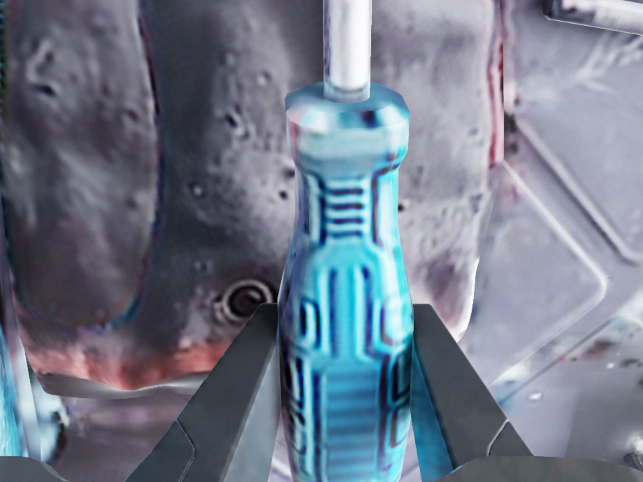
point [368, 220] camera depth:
119 millimetres.
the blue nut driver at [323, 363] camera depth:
129 millimetres.
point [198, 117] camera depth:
143 millimetres.
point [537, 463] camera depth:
34 millimetres.
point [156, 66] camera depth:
139 millimetres.
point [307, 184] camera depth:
117 millimetres.
